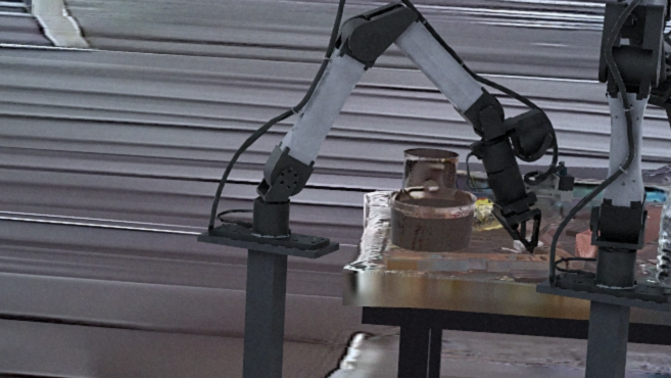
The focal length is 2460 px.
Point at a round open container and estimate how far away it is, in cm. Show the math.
Location: (413, 222)
Opposite edges: (391, 217), (472, 221)
Size in pixels = √((472 − 391)² + (221 − 217)²) = 81 px
Actual size ≈ 14.2 cm
Depth = focal length × actual size / size in pixels = 2460 × 14.2 / 81 = 431.3 cm
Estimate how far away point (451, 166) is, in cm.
447.4
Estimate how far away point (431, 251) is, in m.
4.227
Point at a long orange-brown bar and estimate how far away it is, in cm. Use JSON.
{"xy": [490, 263], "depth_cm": 409.4}
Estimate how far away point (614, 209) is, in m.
3.898
